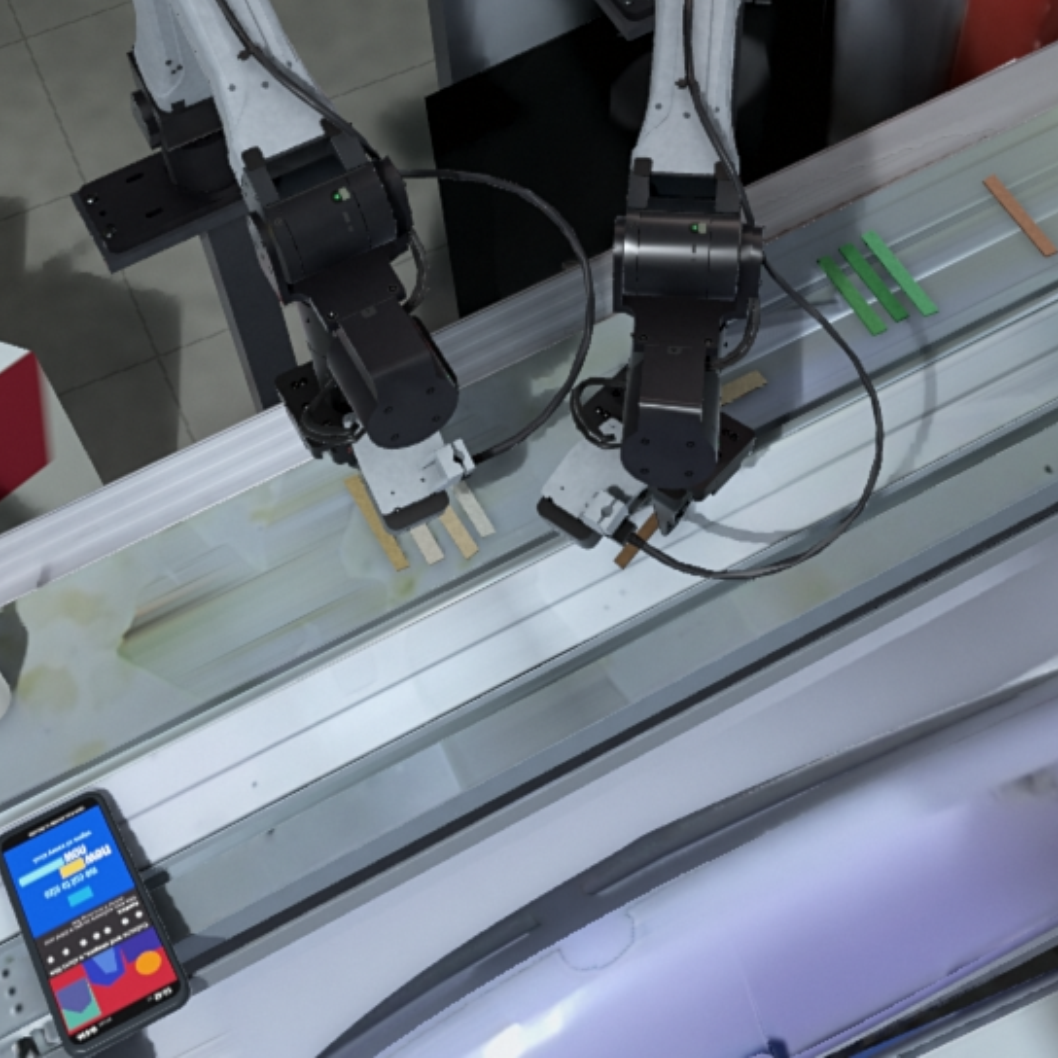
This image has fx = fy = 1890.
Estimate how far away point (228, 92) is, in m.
1.03
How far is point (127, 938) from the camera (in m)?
1.14
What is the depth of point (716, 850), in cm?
124.1
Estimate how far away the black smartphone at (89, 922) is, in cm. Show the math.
Physical size: about 7.8 cm
Opposite edges: (29, 951), (149, 895)
Size in the image = sqrt((149 - 29)^2 + (951 - 895)^2) = 132 px
Depth = focal length * physical size / size in the image = 1890 * 7.8 / 132 = 111.7 cm
